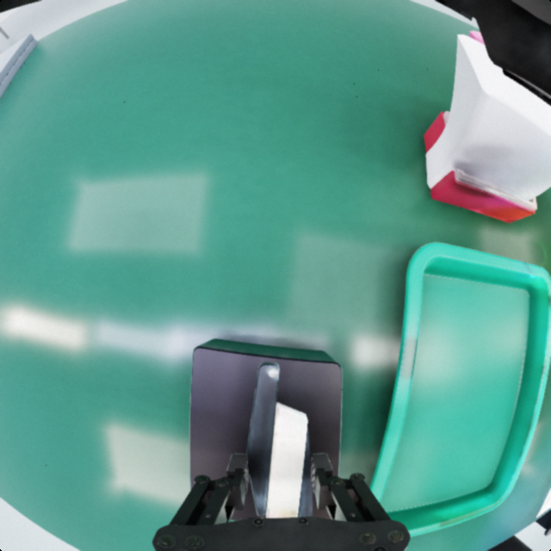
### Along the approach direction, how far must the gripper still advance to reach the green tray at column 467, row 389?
65mm.

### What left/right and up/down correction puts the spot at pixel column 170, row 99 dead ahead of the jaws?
116mm left, then 299mm up.

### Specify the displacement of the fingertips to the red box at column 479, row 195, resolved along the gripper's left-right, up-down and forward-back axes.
177mm right, then 178mm up, then 49mm forward.

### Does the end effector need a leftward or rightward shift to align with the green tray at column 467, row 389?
Right.

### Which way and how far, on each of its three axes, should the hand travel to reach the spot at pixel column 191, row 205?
73mm left, then 168mm up, then 83mm forward.

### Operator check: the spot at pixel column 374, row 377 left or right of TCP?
Right.

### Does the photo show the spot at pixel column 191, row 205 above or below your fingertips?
Above.

